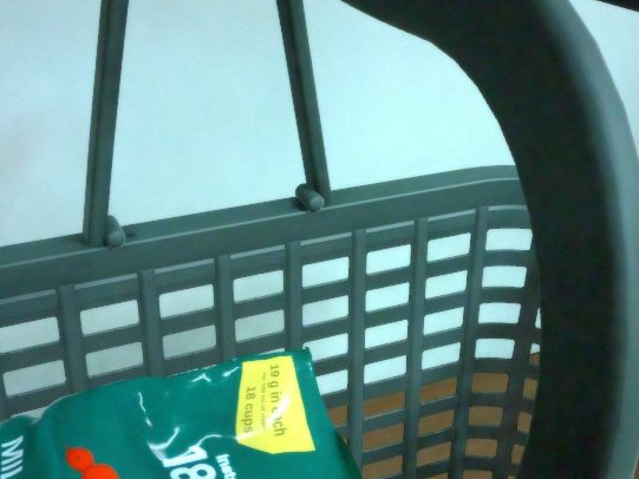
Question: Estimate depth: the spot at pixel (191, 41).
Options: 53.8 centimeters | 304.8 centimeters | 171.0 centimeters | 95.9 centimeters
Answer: 53.8 centimeters

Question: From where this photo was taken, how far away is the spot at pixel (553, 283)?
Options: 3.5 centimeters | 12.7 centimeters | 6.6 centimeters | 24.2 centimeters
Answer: 12.7 centimeters

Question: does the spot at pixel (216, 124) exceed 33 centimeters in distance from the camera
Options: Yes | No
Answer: Yes

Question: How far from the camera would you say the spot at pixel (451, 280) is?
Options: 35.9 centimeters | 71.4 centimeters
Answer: 71.4 centimeters

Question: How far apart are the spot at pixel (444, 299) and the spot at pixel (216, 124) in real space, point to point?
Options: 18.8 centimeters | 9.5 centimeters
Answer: 18.8 centimeters

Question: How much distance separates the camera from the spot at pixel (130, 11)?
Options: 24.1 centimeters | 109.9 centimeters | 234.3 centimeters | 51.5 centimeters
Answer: 51.5 centimeters

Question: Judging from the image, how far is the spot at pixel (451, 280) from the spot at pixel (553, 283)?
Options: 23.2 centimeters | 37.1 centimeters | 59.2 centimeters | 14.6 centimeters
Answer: 59.2 centimeters

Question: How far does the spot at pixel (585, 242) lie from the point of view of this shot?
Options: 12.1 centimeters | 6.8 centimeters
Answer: 12.1 centimeters

